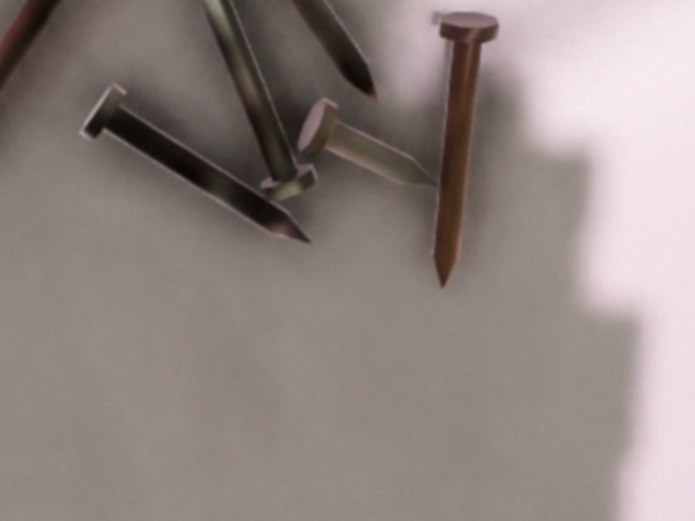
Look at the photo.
The point at (534, 14) lies at roughly 11 centimetres from the camera.
The point at (498, 520) lies at roughly 13 centimetres from the camera.
The loose nail at (451, 191) lies at roughly 11 centimetres from the camera.
From the viewpoint of this photo, the point at (129, 473) is 13 centimetres away.
From the look of it, the point at (181, 368) is 13 centimetres from the camera.
The z-distance from the camera to the point at (671, 246) is 12 centimetres.
The Euclidean distance from the point at (498, 520) to the point at (534, 14) measures 6 centimetres.
From where the picture was taken, the point at (152, 281) is about 12 centimetres away.
